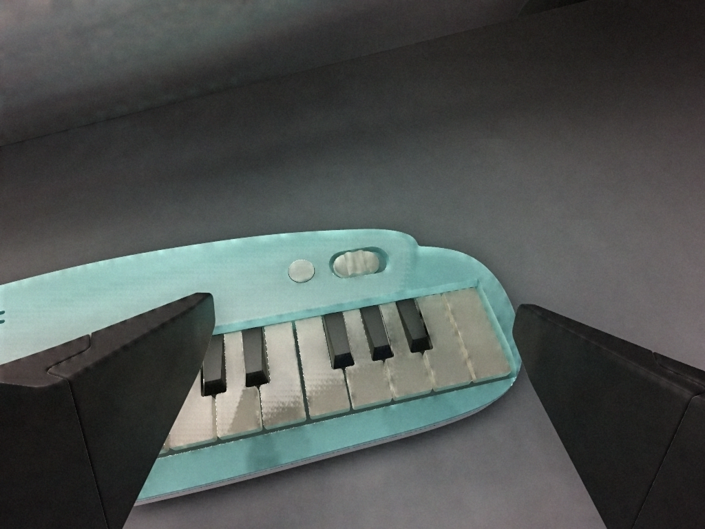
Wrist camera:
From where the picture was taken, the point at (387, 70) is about 0.287 m away.
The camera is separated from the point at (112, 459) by 0.069 m.
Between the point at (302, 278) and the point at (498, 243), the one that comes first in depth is the point at (302, 278).
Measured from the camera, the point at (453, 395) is 0.137 m away.
